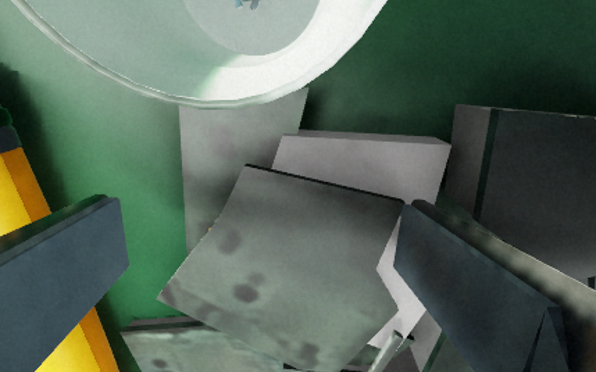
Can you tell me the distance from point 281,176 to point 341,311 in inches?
2.27

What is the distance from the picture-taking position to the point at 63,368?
4.02 inches

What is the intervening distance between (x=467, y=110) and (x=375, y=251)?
1.97 inches

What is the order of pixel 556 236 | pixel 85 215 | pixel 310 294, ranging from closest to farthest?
1. pixel 85 215
2. pixel 556 236
3. pixel 310 294

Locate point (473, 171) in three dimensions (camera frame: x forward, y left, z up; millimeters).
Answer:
(82, -49, 4)

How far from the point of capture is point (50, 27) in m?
0.038

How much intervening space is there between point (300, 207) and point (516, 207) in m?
0.058

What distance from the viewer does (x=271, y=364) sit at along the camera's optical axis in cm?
12.5

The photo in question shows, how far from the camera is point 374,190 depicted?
3.45 inches

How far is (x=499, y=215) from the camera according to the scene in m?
0.078

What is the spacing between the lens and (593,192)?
75mm

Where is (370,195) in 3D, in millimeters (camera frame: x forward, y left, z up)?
(85, -21, -3)

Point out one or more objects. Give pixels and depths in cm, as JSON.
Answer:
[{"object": "grey polygonal slab", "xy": [306, 299], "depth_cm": 10.1}]

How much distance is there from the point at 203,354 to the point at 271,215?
0.283 ft

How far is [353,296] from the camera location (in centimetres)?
10.0

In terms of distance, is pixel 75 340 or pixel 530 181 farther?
pixel 75 340

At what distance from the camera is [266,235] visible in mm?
91

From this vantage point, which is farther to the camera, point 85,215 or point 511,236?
point 511,236
